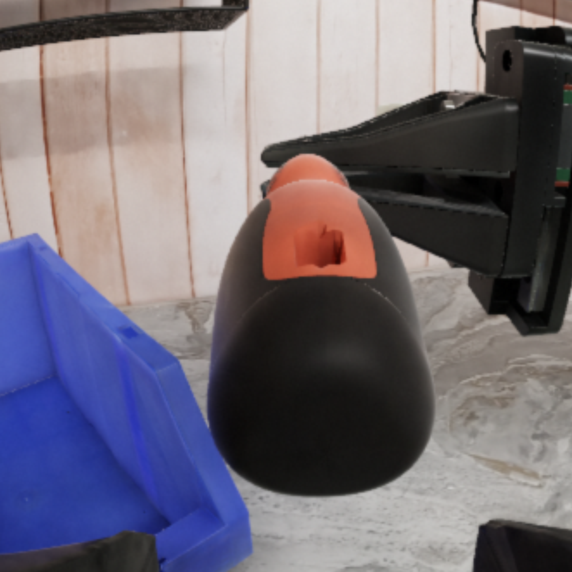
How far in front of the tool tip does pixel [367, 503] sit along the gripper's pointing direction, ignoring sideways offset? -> 6.6 inches.
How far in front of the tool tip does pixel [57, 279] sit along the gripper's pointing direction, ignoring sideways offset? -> 6.5 inches.
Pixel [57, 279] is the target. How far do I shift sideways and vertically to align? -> Left: 5.5 inches / up: 1.8 inches.
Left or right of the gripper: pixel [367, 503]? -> Right.
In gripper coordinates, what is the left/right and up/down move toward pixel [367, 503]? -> Right: 1.2 inches / down: 3.0 inches.
